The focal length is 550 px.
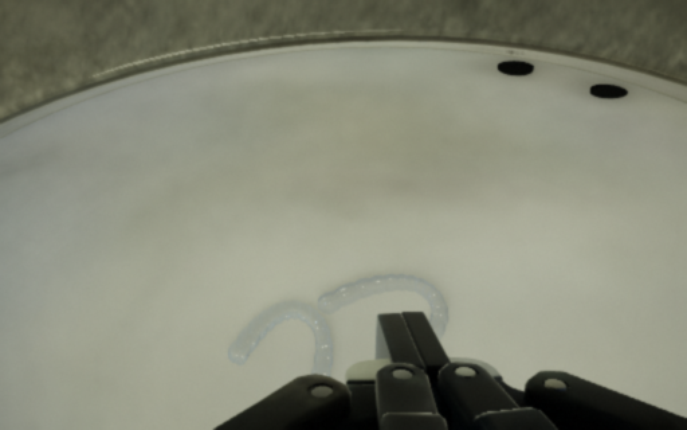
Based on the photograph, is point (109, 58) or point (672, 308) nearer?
point (109, 58)

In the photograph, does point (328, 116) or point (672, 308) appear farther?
point (672, 308)

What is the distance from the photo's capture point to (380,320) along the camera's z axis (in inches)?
6.34

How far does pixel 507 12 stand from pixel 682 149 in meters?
0.107

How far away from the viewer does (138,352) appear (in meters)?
0.272

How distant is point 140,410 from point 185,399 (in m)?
0.023

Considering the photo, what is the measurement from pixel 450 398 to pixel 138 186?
0.480 ft

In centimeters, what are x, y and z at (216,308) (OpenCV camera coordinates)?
(-6.3, 4.6, 27.3)

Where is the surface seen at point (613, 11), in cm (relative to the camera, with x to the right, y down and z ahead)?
(6.3, -4.7, 12.9)

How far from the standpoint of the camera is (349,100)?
196 millimetres

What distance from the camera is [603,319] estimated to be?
0.278 m

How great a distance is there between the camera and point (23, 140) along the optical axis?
158 millimetres

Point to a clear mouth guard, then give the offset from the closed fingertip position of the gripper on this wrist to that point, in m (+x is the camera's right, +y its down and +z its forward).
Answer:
[342,297], offset (-0.017, 0.002, 0.107)

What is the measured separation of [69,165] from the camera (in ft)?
0.606

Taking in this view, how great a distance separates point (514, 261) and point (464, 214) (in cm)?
3.9

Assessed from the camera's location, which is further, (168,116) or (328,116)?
(328,116)

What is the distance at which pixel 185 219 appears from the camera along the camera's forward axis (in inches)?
9.29

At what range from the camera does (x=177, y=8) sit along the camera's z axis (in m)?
0.122
